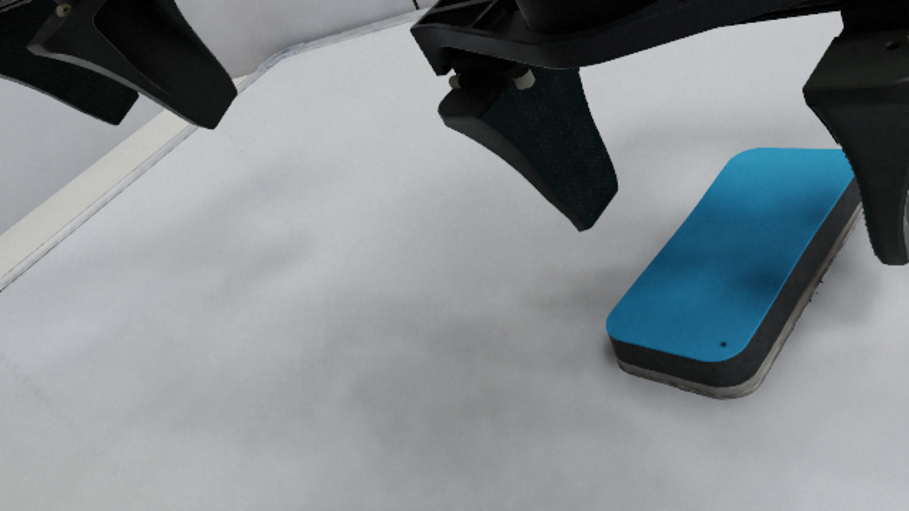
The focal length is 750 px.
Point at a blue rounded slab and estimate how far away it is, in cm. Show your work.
Pixel: (754, 254)
Edges: (680, 225), (804, 307)
Span in pixels = √((804 − 680)² + (307 − 225)²) = 149 px
True span ≈ 5.2 cm
Depth = focal length × true span / span in pixels = 750 × 5.2 / 149 = 26.2 cm
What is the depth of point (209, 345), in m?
0.40
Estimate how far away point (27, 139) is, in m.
0.84
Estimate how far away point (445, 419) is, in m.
0.28
